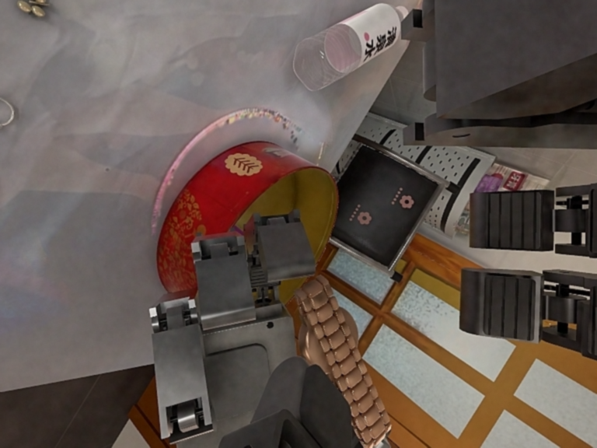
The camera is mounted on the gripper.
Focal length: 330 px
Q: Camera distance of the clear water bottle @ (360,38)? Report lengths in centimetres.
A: 41.7 centimetres
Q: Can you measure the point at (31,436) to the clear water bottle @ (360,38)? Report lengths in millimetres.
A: 1896 millimetres
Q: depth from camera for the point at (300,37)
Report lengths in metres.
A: 0.414 metres
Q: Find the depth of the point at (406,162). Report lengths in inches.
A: 44.3 inches
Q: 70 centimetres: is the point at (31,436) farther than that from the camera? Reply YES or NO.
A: YES
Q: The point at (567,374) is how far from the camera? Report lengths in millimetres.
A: 1178 millimetres
